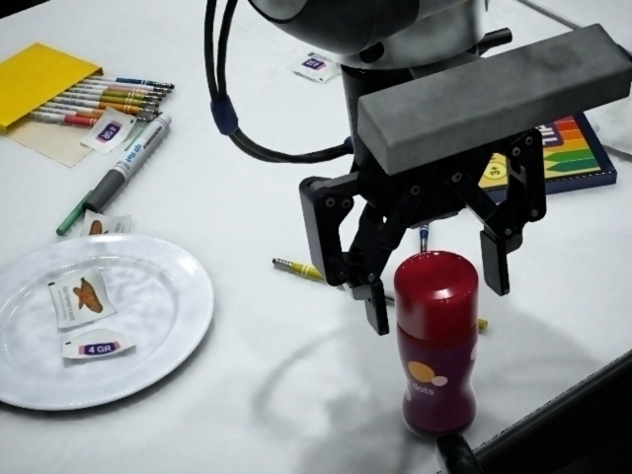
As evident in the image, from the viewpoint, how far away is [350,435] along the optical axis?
0.80 meters

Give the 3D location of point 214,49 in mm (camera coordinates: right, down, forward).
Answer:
(-99, -183, 1201)

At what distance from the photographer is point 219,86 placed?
0.64m

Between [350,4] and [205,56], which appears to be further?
[205,56]

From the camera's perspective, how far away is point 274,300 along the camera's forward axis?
90.8cm

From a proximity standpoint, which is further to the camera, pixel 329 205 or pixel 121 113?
pixel 121 113

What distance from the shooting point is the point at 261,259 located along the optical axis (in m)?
0.95

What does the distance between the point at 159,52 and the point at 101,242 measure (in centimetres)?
30.5

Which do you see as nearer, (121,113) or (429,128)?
(429,128)

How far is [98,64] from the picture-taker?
3.930ft

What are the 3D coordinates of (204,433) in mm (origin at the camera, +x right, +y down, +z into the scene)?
(-73, 130, 812)

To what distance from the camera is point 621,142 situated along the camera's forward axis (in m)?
1.01

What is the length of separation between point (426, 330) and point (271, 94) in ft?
1.50

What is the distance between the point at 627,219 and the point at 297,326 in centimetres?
27.2

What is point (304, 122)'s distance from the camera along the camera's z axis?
3.571 ft

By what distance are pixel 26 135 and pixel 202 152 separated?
17.0cm

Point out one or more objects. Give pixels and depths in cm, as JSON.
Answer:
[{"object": "white plate", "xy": [167, 303], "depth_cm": 91.1}, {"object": "printed packet", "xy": [119, 125], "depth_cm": 109.6}, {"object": "pepper packet", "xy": [70, 302], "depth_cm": 92.0}]

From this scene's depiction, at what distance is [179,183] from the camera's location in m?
1.03
